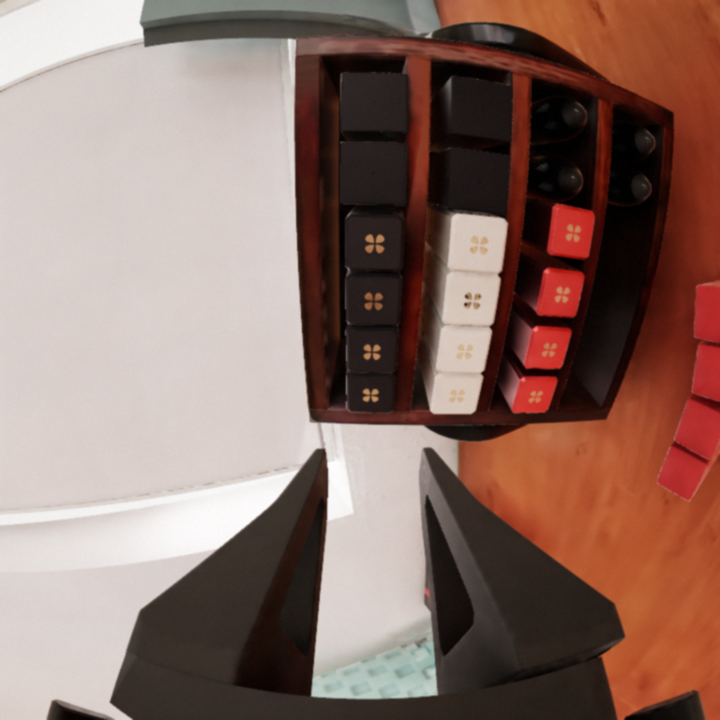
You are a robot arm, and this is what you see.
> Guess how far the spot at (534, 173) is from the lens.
It's roughly 119 mm from the lens.
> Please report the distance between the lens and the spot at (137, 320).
Around 281 mm.
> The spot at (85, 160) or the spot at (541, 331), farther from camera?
My answer is the spot at (85, 160).
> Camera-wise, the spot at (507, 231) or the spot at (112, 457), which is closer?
Looks like the spot at (507, 231).
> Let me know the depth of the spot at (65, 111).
Estimated at 201 mm.
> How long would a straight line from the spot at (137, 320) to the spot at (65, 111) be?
It comes to 248 mm.
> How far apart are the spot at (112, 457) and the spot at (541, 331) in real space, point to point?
My estimate is 386 mm.
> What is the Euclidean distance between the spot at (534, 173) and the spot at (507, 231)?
Straight line: 34 mm.
